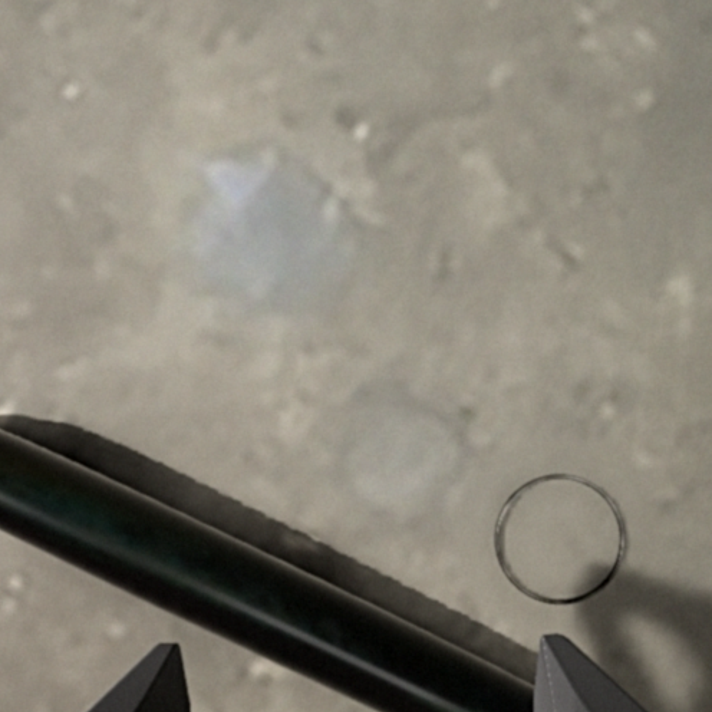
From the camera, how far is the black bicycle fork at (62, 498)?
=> 7.4 inches
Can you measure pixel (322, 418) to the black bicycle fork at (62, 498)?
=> 3.0 inches
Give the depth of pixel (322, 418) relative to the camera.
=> 9.1 inches
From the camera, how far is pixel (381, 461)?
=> 9.0 inches
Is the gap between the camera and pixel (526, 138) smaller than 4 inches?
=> no
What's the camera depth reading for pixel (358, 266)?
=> 9.2 inches
